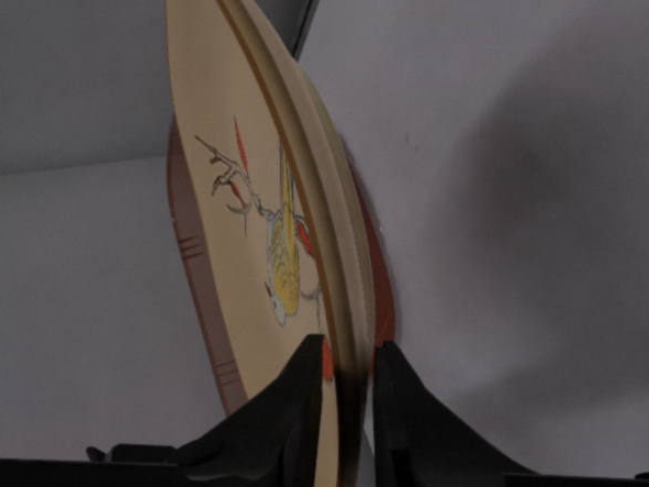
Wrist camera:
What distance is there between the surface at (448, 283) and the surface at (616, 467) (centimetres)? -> 20 centimeters
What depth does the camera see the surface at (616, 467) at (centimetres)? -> 37 centimeters
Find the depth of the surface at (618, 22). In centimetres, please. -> 31 centimeters
